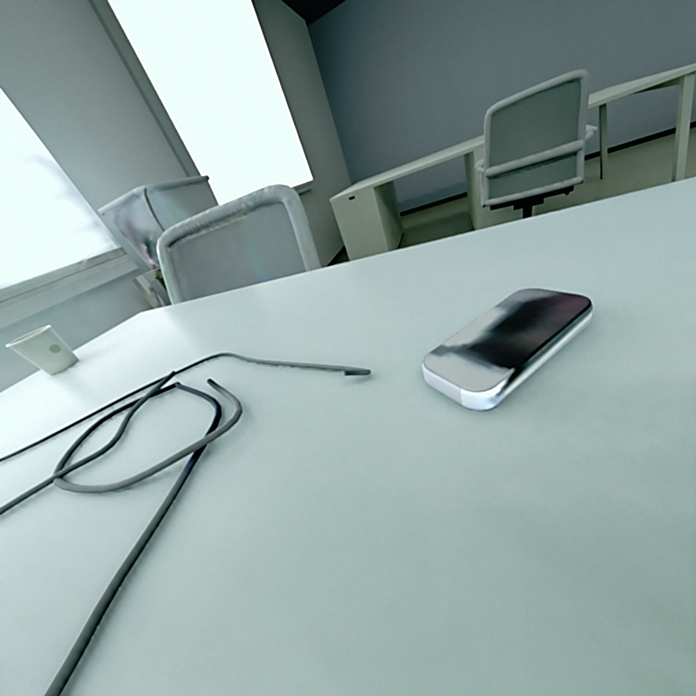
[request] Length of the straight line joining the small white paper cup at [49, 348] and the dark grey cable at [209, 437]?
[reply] Roughly 545 millimetres in a straight line.
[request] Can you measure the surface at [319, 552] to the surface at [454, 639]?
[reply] Around 61 millimetres, point to point.
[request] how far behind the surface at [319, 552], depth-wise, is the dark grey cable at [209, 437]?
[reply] Looks like 68 millimetres.
